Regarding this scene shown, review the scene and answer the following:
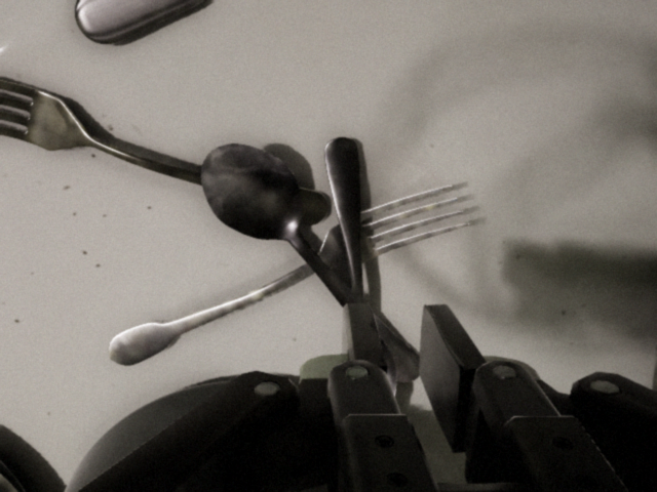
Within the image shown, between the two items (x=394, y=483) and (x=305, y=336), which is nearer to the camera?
(x=394, y=483)

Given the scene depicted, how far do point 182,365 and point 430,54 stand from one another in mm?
186

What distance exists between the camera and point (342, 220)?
276mm

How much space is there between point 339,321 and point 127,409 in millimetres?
115

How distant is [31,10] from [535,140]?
0.722 feet

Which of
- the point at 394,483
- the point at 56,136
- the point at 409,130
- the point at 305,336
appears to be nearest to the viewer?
the point at 394,483

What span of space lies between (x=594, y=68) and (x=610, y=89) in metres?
0.013

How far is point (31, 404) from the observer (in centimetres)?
30.5

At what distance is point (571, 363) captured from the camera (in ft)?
1.069

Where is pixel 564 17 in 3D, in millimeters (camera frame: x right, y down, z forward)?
(101, -98, 266)

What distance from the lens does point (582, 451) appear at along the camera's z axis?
0.308 feet

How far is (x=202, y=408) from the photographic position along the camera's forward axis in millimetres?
110

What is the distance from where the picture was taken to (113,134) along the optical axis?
264 mm

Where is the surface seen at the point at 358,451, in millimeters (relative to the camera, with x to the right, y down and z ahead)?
(4, 30, 92)

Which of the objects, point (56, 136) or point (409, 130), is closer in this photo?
point (56, 136)

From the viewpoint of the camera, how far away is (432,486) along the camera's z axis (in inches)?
3.34

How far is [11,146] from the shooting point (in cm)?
26.1
